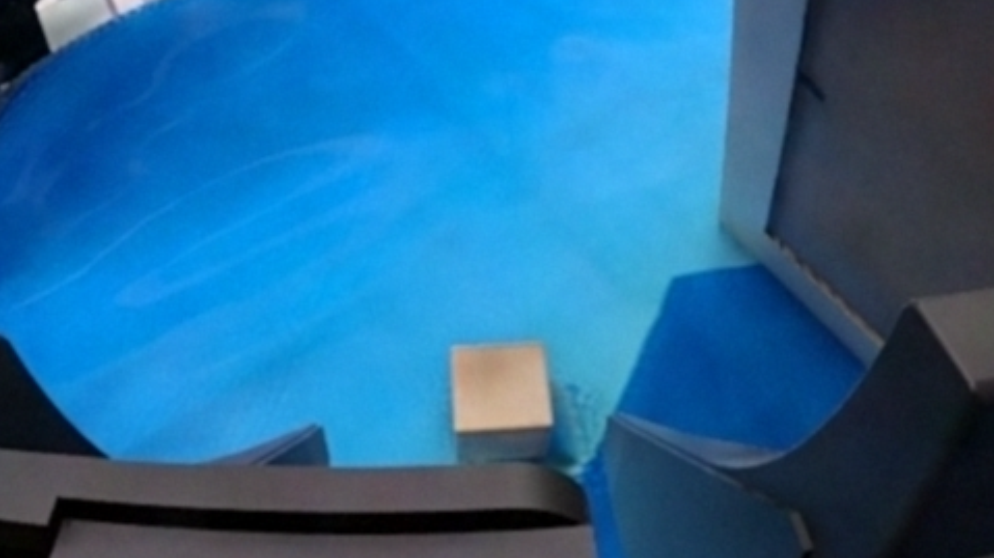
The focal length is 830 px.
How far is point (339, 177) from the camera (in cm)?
34.7
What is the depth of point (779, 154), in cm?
24.5
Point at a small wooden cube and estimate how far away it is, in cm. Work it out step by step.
Pixel: (486, 426)
Endpoints: (452, 403), (549, 399)
Span in pixels = √((549 - 452)² + (403 - 399)²) = 97 px
Physical span ≈ 3.0 cm
Depth = focal length × physical span / span in pixels = 830 × 3.0 / 97 = 25.7 cm
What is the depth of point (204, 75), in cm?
38.4
